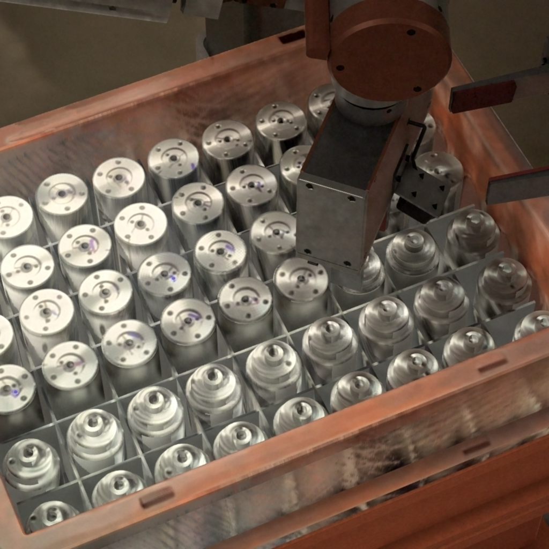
depth to the spot at pixel <111, 198>	1.25 meters.
the spot at pixel <165, 343> to the spot at pixel <165, 203> straight line	0.13 meters.
camera depth of the spot at pixel <440, 133>	1.31 meters.
the spot at pixel <165, 203> distance to camera	1.28 meters.
